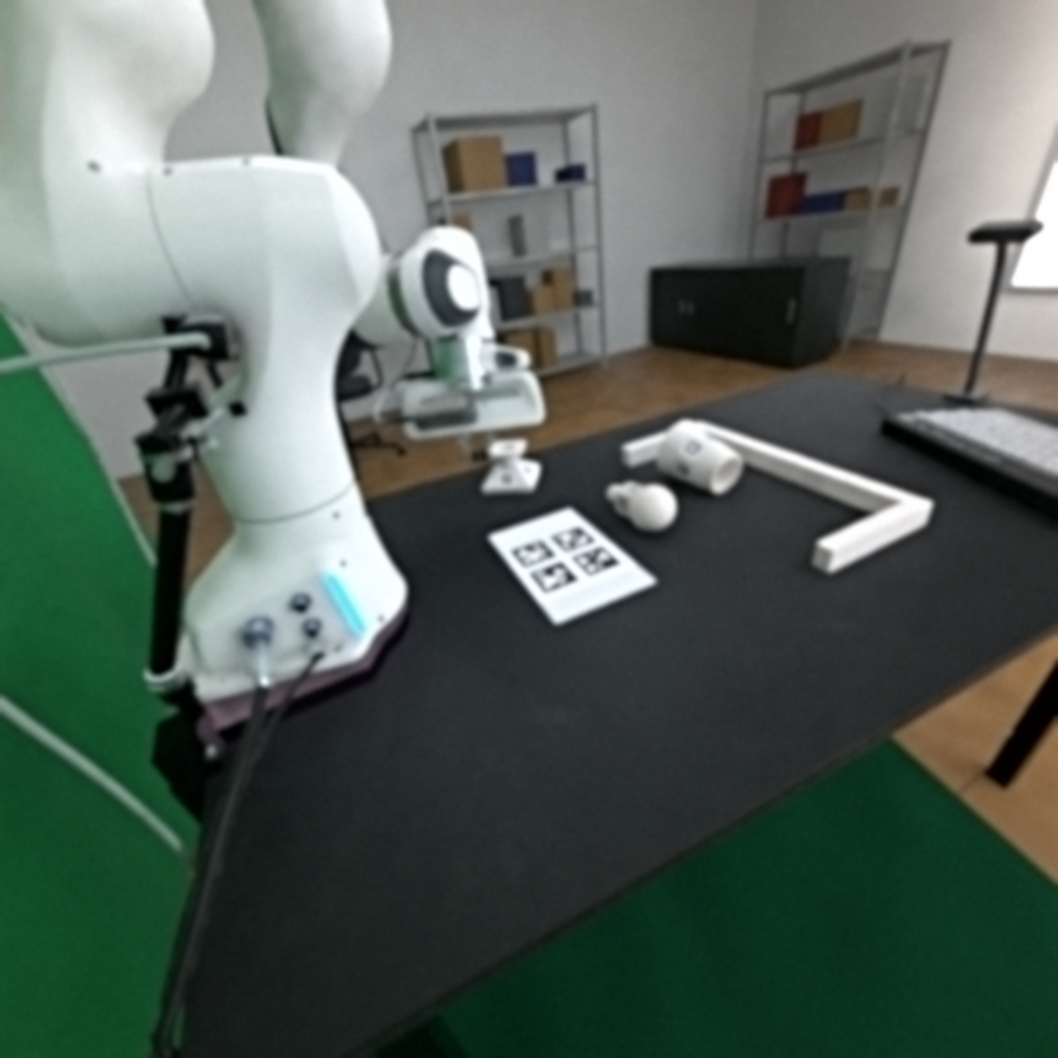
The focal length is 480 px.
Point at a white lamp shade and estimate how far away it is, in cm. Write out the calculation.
Pixel: (705, 458)
Edge pixels: (662, 439), (737, 476)
Size in the image = sqrt((737 - 662)**2 + (476 - 439)**2) = 84 px
Actual size ~ 12.2 cm
Distance = focal length * actual size / size in the image = 480 * 12.2 / 84 = 69.7 cm
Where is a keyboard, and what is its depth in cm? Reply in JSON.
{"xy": [1012, 468], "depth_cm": 61.9}
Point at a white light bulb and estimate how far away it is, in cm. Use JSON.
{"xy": [660, 505], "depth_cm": 61.4}
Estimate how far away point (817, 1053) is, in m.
0.714
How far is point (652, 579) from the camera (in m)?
0.562
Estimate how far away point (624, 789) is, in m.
0.360
